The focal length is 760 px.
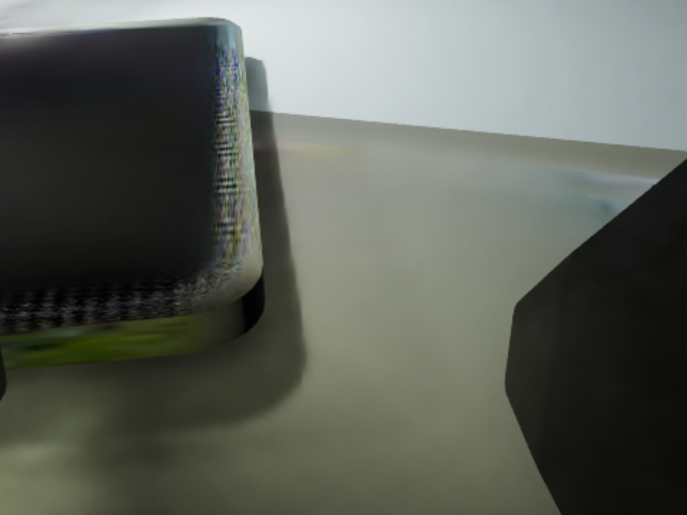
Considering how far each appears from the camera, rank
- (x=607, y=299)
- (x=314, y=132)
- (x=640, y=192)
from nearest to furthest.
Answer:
(x=607, y=299), (x=640, y=192), (x=314, y=132)

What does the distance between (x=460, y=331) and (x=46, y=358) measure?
72mm

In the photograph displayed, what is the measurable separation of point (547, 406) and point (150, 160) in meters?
0.115

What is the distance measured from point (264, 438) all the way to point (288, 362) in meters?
0.017

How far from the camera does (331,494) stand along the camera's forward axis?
0.107 m

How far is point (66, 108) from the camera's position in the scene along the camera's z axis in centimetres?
19.1

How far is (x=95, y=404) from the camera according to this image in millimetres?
121

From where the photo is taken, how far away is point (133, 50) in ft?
0.744

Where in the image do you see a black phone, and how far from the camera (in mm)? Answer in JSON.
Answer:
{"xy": [2, 192], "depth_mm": 154}

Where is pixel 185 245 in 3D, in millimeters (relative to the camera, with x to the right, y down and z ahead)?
(-29, -2, 138)

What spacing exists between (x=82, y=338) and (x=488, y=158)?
0.114 meters

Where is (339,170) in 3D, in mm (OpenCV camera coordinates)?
(-1, -21, 188)

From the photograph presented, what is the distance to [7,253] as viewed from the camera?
13.5 cm

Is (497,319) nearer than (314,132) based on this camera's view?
Yes

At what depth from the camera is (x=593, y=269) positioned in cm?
6.5

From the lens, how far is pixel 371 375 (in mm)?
127

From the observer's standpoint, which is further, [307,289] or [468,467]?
[307,289]

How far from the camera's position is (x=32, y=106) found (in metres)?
0.192
